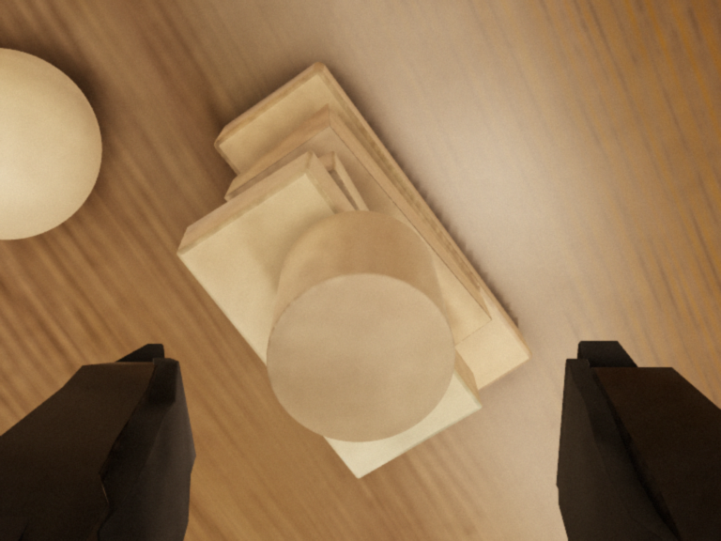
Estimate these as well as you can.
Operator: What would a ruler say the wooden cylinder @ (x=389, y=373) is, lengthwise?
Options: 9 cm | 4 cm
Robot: 4 cm
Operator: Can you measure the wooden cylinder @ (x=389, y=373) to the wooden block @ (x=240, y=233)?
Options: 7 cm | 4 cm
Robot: 4 cm
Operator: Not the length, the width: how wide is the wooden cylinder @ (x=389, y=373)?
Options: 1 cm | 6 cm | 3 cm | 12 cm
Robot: 3 cm
